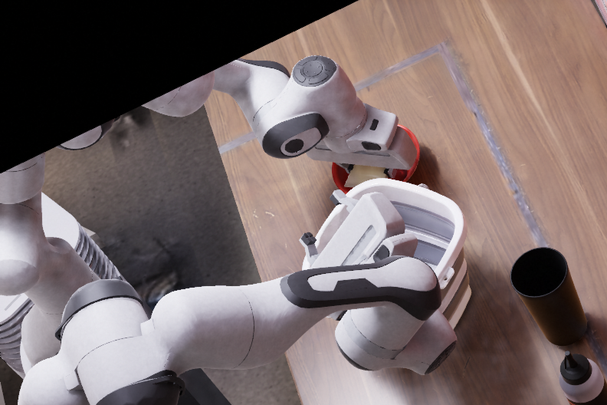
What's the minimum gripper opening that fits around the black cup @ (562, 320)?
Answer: 0.08 meters
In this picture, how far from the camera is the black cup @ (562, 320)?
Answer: 2.70 meters
